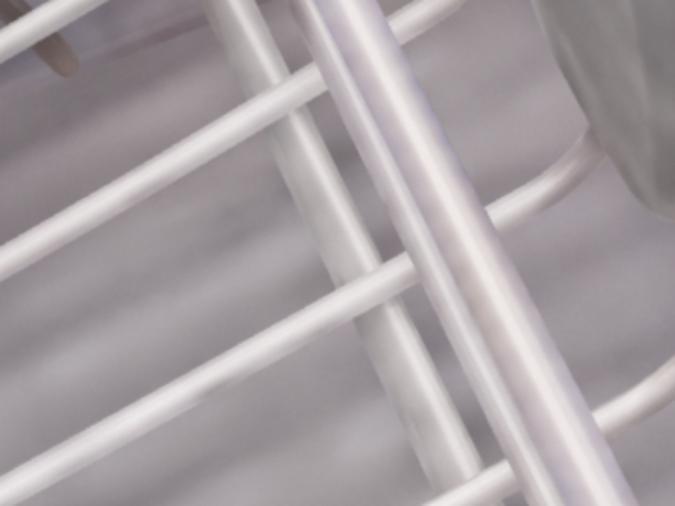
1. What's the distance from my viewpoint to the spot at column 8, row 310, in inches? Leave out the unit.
12.3
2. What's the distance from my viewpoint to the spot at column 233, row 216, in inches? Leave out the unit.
12.1
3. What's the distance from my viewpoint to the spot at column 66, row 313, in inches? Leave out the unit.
12.2
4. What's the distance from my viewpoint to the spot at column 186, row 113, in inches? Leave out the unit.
12.5
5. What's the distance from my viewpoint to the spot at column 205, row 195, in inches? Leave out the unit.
12.3
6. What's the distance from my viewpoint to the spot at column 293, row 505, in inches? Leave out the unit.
11.3
